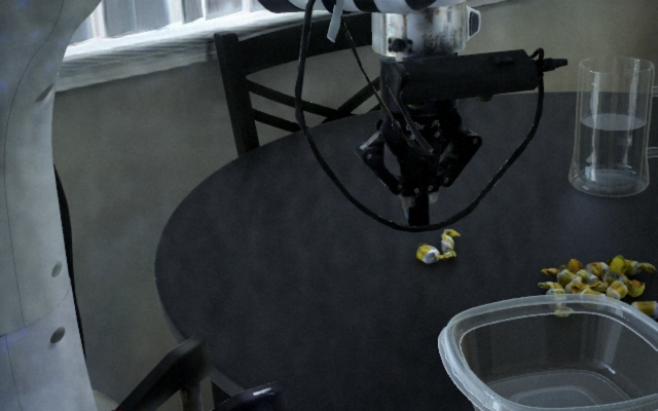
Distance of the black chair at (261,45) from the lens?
1529 mm
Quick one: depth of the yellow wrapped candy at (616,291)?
958 mm
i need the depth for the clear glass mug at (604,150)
1198 mm
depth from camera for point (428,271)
1041 mm
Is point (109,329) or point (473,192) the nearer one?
Point (473,192)
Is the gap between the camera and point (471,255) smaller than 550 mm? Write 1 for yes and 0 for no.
0
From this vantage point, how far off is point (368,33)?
1666 mm
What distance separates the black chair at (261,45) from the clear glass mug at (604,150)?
568 mm
